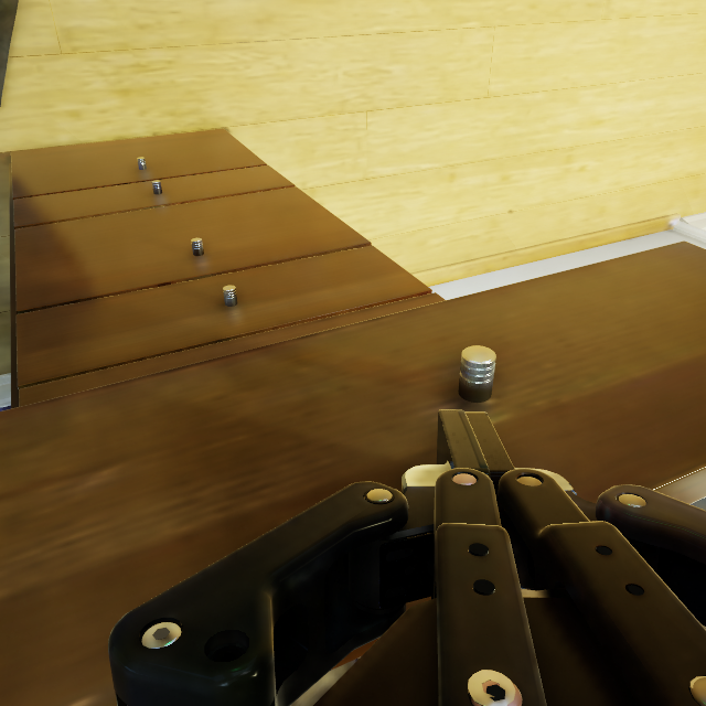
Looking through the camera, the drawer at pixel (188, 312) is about 54 cm away.
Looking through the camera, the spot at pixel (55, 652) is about 13 cm away.
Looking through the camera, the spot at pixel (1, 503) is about 17 cm away.
